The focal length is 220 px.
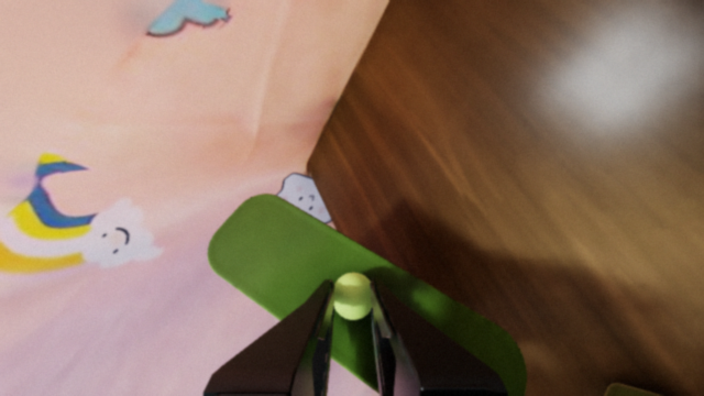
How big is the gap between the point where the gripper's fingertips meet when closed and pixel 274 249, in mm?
59

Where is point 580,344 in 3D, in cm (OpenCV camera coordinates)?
(18.5, 11.9, 18.2)

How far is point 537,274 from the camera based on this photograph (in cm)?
19.6

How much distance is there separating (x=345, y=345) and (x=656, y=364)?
0.21 meters

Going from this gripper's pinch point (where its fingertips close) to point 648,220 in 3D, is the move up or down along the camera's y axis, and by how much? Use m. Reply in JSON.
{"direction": "up", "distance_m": 0.040}

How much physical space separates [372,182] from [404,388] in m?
0.28

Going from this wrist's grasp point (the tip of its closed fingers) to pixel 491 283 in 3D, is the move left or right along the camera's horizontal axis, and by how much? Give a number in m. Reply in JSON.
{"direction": "right", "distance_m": 0.140}

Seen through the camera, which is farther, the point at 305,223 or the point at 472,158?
the point at 472,158

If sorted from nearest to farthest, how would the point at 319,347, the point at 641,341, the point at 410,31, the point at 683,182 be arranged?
1. the point at 319,347
2. the point at 683,182
3. the point at 641,341
4. the point at 410,31

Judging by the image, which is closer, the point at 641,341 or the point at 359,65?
the point at 641,341

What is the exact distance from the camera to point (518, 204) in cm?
19.7

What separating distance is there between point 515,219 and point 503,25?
0.16m

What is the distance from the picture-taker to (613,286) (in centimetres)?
16.2

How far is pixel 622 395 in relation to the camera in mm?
151

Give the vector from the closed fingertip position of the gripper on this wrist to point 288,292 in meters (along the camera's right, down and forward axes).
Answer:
(-0.039, 0.003, 0.006)

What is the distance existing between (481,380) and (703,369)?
0.698ft

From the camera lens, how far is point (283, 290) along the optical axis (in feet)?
0.45

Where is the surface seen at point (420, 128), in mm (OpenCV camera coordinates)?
(79, -80, 257)

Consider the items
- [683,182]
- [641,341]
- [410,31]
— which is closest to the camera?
[683,182]

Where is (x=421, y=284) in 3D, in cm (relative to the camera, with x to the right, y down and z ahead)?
(4.3, 5.4, 14.0)

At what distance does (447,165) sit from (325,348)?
0.21 metres

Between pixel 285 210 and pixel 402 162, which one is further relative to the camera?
pixel 402 162

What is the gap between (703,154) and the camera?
4.94 inches

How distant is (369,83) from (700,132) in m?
0.28

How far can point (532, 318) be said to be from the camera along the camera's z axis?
0.20m

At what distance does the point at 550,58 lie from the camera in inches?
6.51

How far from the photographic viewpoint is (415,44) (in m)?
0.24
